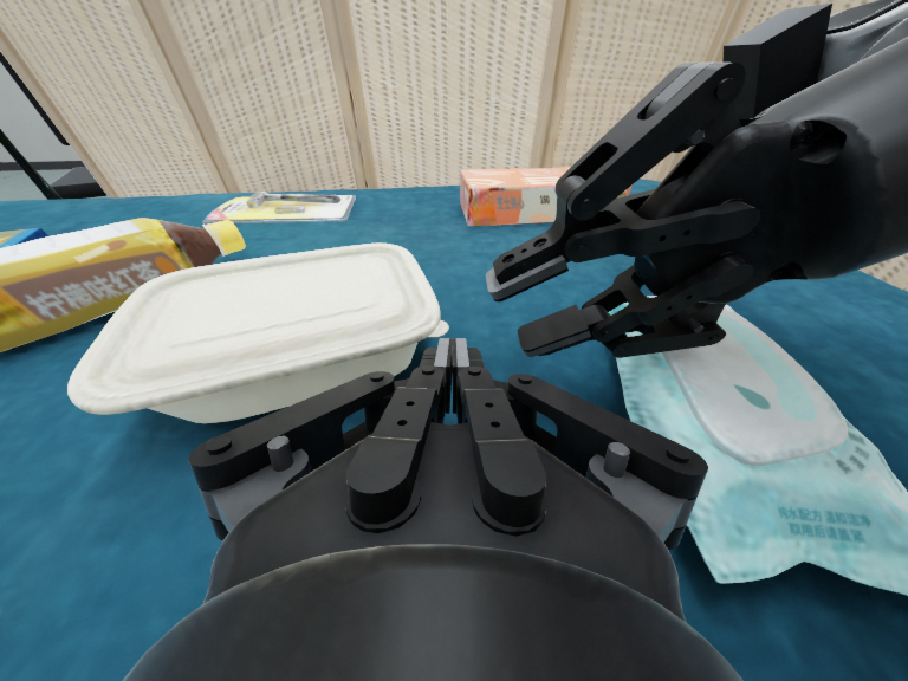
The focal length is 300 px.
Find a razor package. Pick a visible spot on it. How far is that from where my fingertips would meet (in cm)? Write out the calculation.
Where the fingertips would meet: pixel (452, 361), depth ≈ 15.4 cm
Razor package: pixel (306, 212), depth ≈ 43.9 cm
Ahead = object depth − fingertip depth = 43.9 − 15.4 = 28.5 cm
Right of the fingertips ≈ -21.3 cm
Down from the fingertips ≈ -19.7 cm
Distance = √(ahead² + right² + down²) = √(28.5² + (-21.3)² + (-19.7)²) = 40.7 cm
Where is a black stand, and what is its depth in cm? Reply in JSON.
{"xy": [43, 188], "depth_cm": 78.7}
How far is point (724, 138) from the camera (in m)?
0.109
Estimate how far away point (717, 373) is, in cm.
17.4
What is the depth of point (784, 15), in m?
0.140
